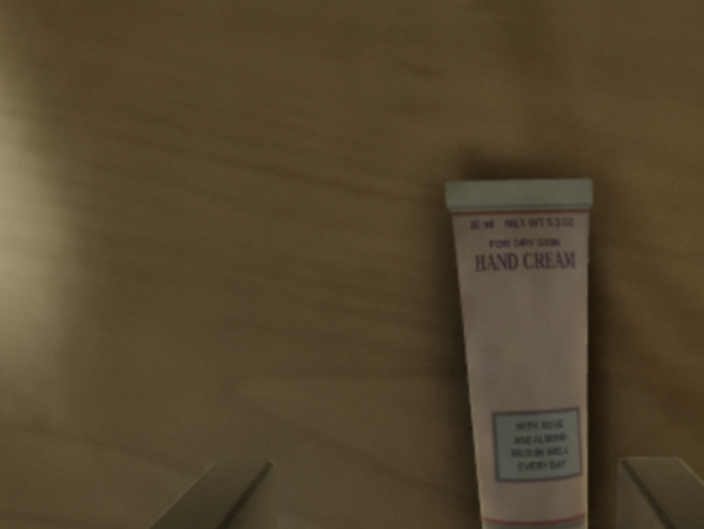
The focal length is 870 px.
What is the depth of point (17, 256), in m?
0.17
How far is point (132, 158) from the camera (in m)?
0.17
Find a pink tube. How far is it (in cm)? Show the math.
Position in the image: (544, 494)
Endpoints: (467, 368), (587, 368)
Size in the image = 587 - 467 = 120 px
Physical size ≈ 2.3 cm
Depth = focal length * physical size / size in the image = 870 * 2.3 / 120 = 16.7 cm
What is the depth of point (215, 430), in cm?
17.7
